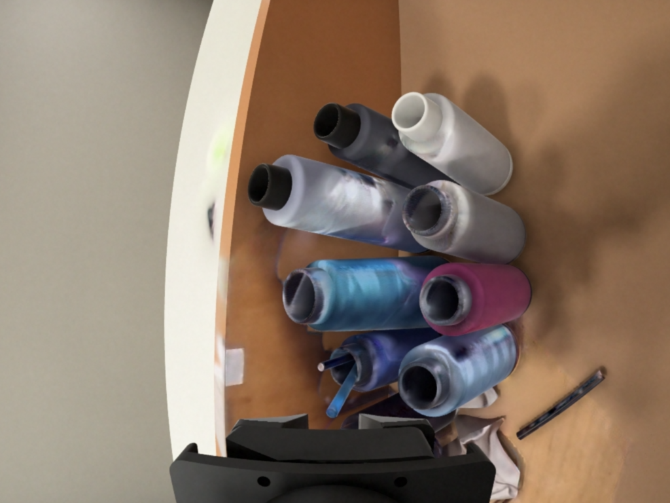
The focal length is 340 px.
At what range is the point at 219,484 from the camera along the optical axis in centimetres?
8.3

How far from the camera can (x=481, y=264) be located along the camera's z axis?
0.678 feet

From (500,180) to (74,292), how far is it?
68.25 inches

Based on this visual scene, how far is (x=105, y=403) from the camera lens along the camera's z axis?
1.358 m

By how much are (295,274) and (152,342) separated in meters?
1.708

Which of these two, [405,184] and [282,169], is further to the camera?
[405,184]

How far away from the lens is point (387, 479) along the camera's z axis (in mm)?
83

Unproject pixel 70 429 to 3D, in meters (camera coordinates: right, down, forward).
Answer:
(-1.334, 0.895, 1.199)

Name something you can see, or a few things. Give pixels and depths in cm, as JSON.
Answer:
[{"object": "light grey thread cone", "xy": [453, 227], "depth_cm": 18.5}, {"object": "teal thread cone", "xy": [322, 291], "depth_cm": 19.7}, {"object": "pink thread cone", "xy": [456, 297], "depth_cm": 21.8}, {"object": "blue pencil", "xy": [352, 374], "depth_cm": 23.4}, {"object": "white thread cone", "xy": [465, 155], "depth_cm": 21.8}, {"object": "light blue thread cone", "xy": [460, 380], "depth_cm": 18.2}]

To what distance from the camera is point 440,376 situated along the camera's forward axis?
0.595 ft

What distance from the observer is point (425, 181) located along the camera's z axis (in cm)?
27.7

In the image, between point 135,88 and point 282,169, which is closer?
point 282,169

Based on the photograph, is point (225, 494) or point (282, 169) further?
point (282, 169)

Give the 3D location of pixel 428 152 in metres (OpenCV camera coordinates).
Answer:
(0.060, -0.063, 0.208)

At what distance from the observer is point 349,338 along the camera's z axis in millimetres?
260

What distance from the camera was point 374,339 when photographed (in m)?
0.251

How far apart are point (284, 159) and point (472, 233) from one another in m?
0.126

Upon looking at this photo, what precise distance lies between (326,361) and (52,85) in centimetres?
187.1
